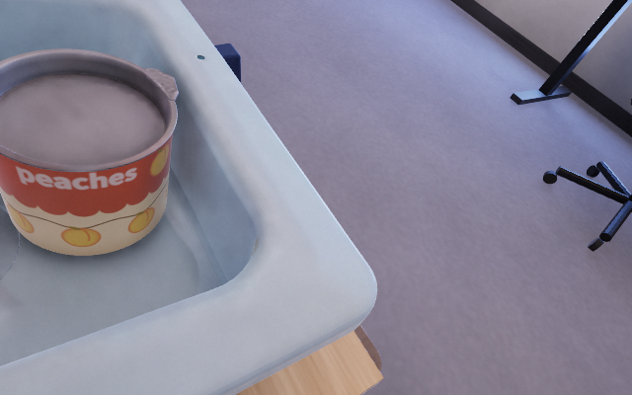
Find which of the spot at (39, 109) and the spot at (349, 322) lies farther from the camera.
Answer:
The spot at (39, 109).
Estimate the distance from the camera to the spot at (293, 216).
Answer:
14.2 cm.
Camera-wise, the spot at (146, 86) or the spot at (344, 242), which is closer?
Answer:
The spot at (344, 242).
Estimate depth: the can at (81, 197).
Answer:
13.8 cm.
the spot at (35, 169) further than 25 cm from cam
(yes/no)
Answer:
No.
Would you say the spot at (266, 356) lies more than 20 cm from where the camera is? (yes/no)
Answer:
No.
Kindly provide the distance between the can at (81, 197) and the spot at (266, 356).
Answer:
8.6 cm.
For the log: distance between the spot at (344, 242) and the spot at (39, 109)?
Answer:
12.3 cm.
